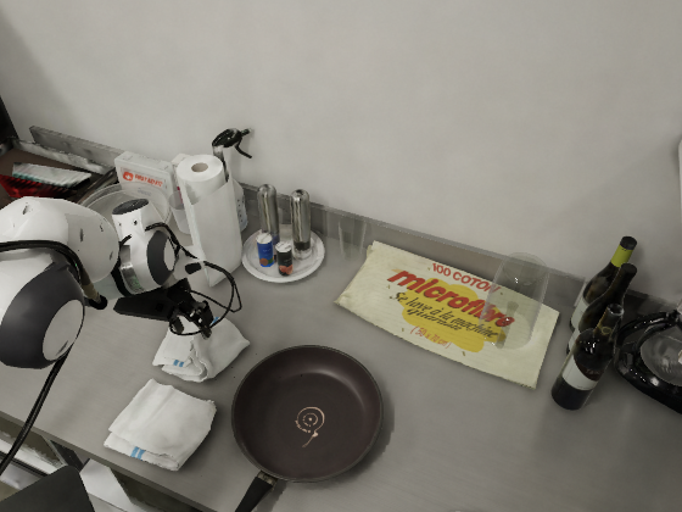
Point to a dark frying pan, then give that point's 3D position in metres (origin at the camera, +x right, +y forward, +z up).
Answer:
[295, 432], at (-0.096, 1.162, -0.368)

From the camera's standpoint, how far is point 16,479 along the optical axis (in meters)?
1.886

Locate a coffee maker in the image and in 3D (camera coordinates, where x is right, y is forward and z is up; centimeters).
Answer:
(635, 374), at (65.3, 123.4, -26.4)

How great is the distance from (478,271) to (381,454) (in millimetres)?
562

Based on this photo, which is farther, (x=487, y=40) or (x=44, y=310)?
(x=487, y=40)

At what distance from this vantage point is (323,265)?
1.519 meters

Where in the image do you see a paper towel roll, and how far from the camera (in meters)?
(201, 189), 1.341 meters

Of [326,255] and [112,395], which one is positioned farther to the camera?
[326,255]

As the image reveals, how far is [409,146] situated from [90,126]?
1035 mm

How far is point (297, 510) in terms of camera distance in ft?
3.457

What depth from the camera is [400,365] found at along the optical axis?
4.230ft

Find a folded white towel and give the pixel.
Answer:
[163,441]

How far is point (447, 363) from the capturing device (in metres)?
1.293

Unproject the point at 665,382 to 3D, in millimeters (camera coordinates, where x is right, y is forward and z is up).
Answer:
(708, 1212, -275)

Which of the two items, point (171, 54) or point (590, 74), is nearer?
point (590, 74)

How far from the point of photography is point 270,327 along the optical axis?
136.4 cm

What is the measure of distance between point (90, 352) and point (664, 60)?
1.338 metres

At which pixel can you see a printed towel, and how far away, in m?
[447, 301], 1.421 m

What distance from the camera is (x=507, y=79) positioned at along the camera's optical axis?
1118mm

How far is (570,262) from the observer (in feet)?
4.432

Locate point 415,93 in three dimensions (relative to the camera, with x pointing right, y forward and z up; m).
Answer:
(0.165, 1.216, 0.358)

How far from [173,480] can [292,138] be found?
847mm
